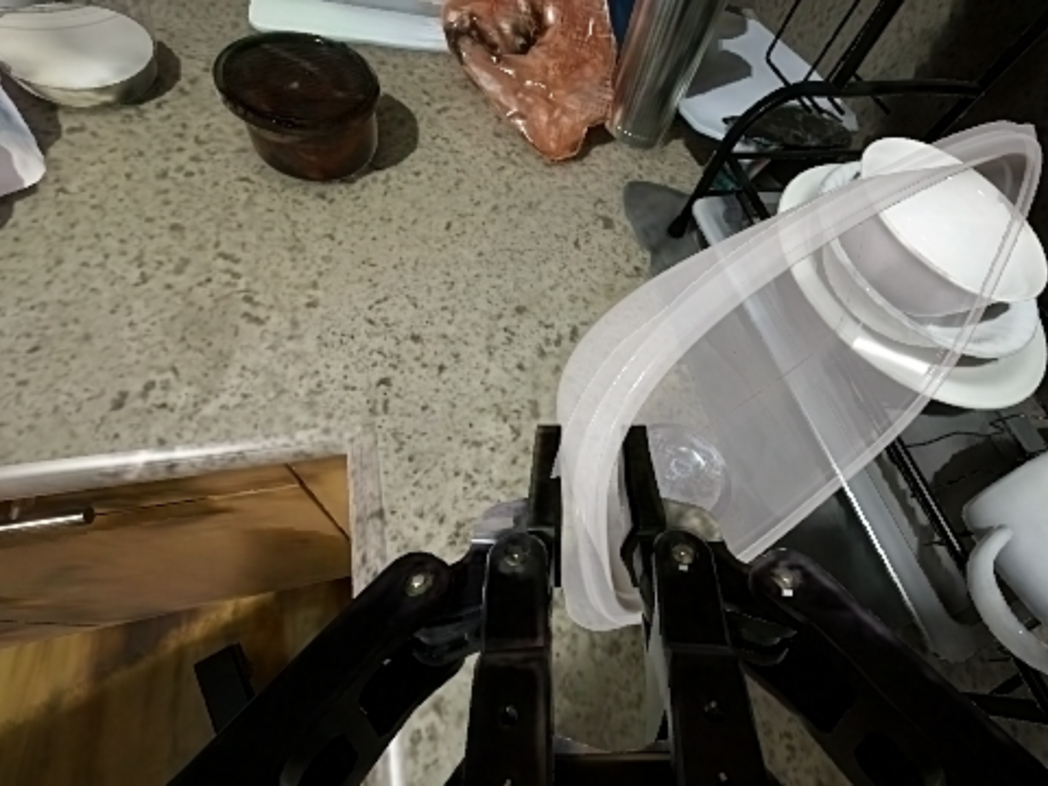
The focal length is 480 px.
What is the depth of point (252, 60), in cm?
34.9
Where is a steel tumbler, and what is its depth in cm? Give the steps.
Position in the image: (664, 68)
Endpoints: (622, 47), (691, 79)
Apparent size = sqrt((691 - 622)**2 + (79 - 47)**2) = 76 px
Actual size ~ 6.9 cm
Distance = focal length * actual size / apparent size = 480 * 6.9 / 76 = 43.6 cm
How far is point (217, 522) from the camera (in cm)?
46.8
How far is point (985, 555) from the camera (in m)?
0.244
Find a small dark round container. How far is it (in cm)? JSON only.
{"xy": [322, 86], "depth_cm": 35.4}
